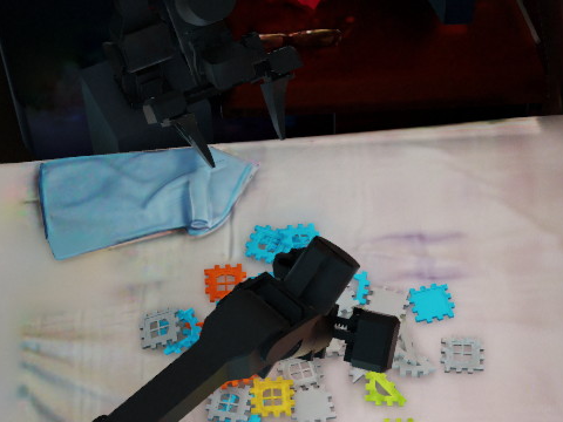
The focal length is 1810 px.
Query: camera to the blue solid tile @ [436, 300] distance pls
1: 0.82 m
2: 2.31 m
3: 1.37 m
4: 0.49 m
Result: 2
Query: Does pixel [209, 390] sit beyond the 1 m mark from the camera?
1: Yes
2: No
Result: 1
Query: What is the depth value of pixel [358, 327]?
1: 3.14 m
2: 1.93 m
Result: 2
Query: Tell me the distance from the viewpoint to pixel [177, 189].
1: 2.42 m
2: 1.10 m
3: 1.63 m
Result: 1
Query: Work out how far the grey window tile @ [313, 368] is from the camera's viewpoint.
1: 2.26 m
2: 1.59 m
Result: 1
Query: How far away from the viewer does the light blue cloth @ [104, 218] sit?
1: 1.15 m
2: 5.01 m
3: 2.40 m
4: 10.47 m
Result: 3
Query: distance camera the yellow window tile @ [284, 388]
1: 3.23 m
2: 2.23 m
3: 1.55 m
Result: 2
